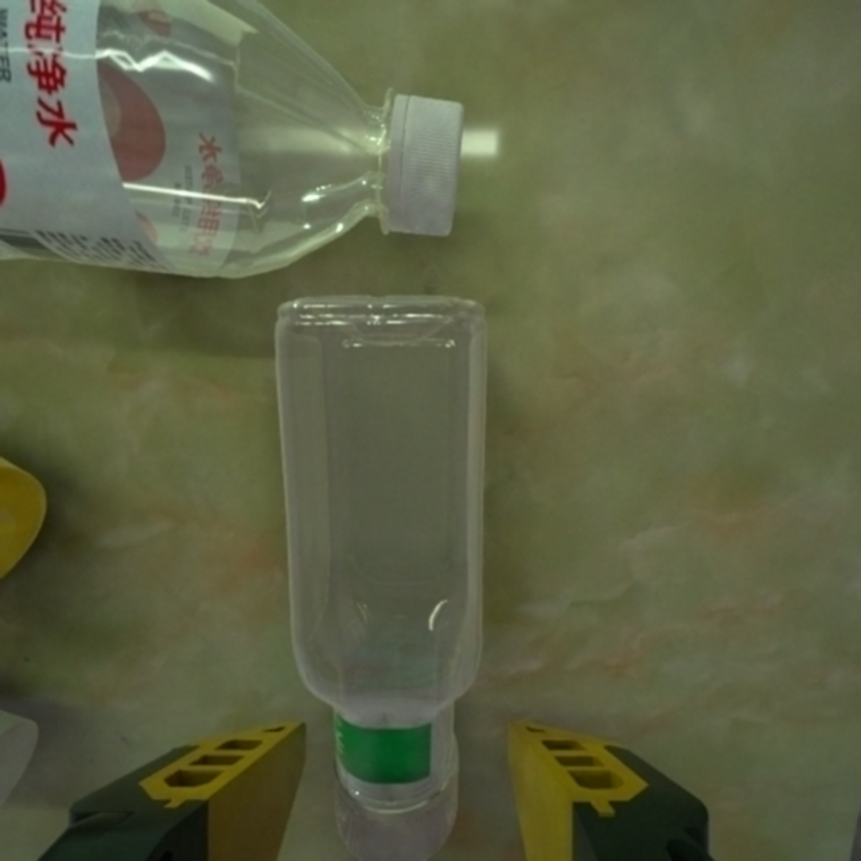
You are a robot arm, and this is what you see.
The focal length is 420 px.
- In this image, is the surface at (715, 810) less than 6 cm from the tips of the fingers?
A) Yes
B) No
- B
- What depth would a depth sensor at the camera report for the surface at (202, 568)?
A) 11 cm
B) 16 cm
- B
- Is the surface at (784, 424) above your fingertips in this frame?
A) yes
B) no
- A
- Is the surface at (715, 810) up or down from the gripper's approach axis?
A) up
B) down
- B
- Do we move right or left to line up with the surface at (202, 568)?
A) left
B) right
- A
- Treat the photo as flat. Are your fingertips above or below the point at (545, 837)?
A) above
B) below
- A
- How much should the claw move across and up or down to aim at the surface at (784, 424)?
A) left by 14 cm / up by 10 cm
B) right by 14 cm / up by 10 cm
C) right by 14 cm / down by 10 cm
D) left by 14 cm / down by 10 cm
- B
